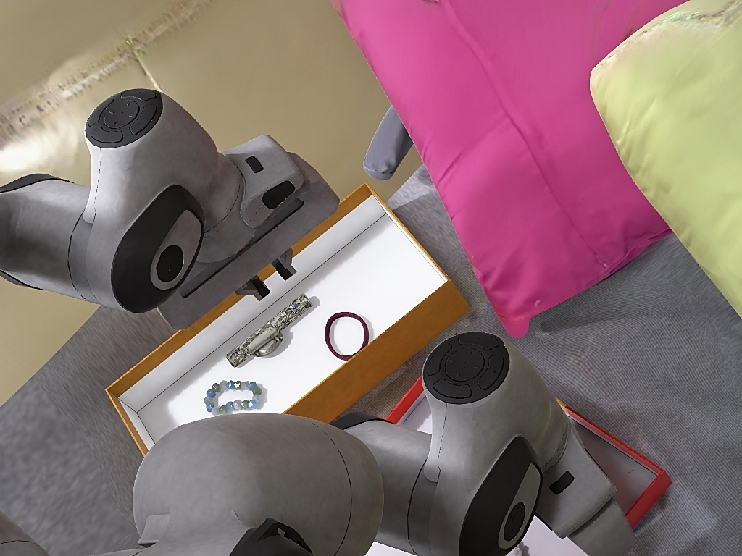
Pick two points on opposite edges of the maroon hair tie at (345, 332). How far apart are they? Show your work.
True size ≈ 4.8 cm
Opposite edges: (328, 347), (363, 319)
Apparent size = √((363 − 328)² + (347 − 319)²) = 45 px
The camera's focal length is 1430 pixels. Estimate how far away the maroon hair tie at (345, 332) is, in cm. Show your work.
Depth = focal length × true size ÷ apparent size = 1430 × 4.8 ÷ 45 = 152.5 cm
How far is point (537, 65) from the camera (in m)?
1.385
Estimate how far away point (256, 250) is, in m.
1.335
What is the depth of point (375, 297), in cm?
154.1
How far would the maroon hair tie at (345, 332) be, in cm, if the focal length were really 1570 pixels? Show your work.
Depth = focal length × true size ÷ apparent size = 1570 × 4.8 ÷ 45 = 167.5 cm
